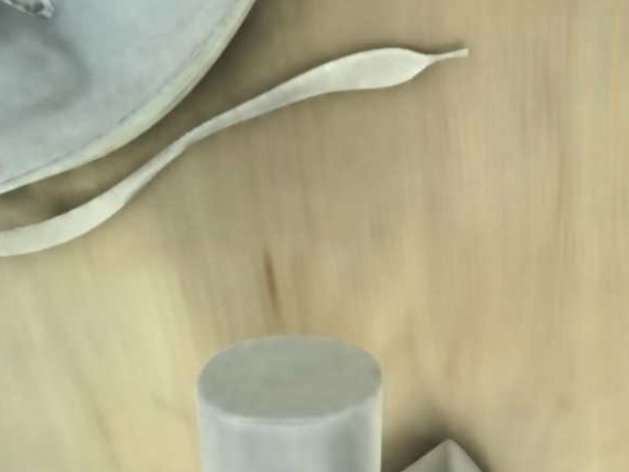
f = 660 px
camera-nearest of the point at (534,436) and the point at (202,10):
point at (202,10)
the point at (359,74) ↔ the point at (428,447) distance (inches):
4.8
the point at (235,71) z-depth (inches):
7.2
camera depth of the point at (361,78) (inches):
7.1
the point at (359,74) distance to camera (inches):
7.0
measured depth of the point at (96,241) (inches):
7.8
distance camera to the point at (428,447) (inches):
8.5
